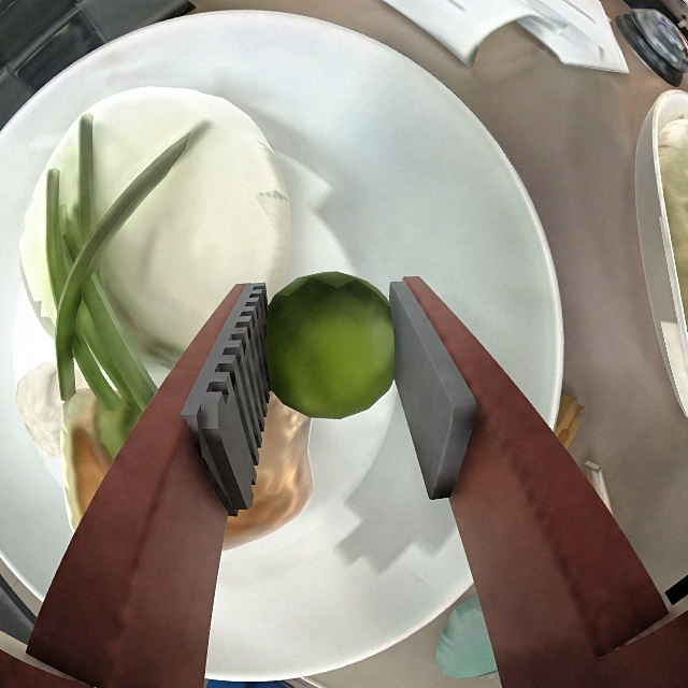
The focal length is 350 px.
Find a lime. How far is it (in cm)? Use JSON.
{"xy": [320, 327], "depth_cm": 6.3}
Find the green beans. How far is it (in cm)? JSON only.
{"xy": [74, 296], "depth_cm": 6.9}
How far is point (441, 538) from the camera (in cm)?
9.4
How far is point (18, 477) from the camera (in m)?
0.099
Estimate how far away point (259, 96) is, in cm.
10.0
